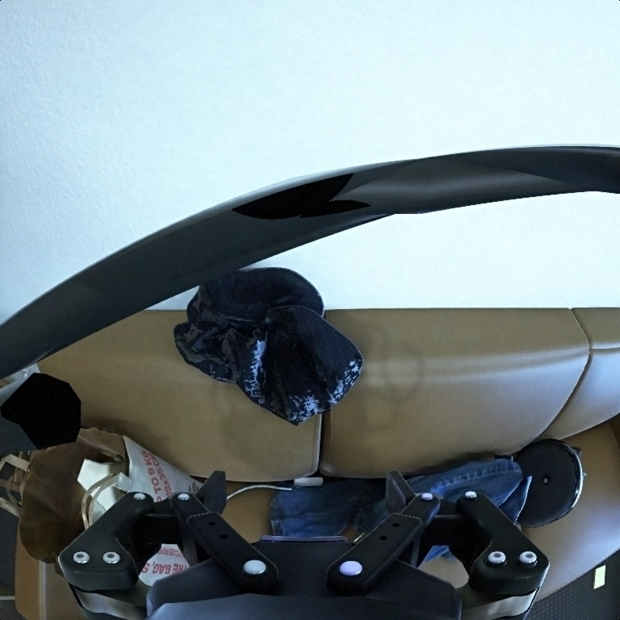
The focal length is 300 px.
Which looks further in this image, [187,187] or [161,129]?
[187,187]

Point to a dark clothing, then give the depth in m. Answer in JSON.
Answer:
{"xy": [299, 369], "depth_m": 0.371}

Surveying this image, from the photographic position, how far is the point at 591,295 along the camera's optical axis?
48.7cm

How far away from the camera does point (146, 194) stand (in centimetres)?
32.7

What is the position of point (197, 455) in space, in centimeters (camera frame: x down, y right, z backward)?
(27.6, -21.3, -49.9)

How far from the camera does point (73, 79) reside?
0.622 feet

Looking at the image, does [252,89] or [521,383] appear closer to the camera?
[252,89]

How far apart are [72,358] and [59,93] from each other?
1.442 feet

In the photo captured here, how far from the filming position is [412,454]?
506 millimetres

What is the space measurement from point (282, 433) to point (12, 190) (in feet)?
1.97

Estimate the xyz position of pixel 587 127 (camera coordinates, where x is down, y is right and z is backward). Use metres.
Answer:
(-0.240, 0.366, -0.223)

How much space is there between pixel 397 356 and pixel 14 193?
0.67 m

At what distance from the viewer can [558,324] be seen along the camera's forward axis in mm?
486

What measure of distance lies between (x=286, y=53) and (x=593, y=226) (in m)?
0.54

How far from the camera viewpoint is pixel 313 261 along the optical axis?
1.407 feet

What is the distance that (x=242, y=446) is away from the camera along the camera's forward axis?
48.4 cm

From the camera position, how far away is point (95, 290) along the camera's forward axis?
0.059ft

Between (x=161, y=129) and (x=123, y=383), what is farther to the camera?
(x=123, y=383)
